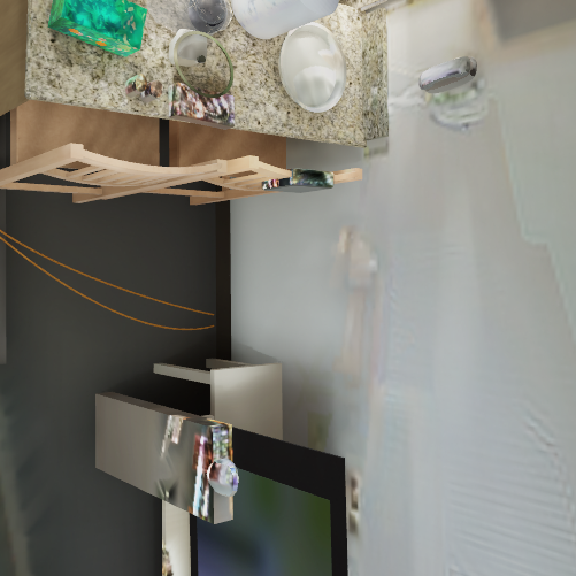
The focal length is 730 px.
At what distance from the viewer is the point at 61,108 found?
87.04 inches

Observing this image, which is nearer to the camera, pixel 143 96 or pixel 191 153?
pixel 143 96

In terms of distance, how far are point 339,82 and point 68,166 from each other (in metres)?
0.938

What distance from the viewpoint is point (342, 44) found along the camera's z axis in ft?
8.210

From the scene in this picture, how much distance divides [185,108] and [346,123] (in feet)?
2.226

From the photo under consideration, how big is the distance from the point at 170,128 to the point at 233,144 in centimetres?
23.2

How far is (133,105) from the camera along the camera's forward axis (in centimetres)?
201.8

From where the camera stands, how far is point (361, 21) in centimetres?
255.8

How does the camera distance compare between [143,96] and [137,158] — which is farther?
[137,158]

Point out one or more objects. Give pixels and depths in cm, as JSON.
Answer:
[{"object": "green box", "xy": [86, 10], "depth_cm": 183.1}, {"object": "paper towel roll", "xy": [296, 0], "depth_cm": 202.4}, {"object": "wooden chair", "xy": [51, 140], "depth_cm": 219.2}, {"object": "white dish", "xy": [310, 81], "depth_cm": 240.8}]

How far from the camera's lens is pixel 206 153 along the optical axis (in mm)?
2535

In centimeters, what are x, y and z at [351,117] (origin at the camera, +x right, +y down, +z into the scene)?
(22.0, -59.4, 253.3)

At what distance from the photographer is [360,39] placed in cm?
255.7

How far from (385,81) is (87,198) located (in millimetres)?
1203

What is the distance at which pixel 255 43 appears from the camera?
2275 millimetres

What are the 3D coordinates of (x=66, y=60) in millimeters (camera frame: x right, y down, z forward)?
(-580, -596, 1896)

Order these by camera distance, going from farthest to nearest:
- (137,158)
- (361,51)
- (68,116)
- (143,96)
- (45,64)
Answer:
1. (361,51)
2. (137,158)
3. (68,116)
4. (143,96)
5. (45,64)

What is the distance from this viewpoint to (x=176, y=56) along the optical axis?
2.019 m
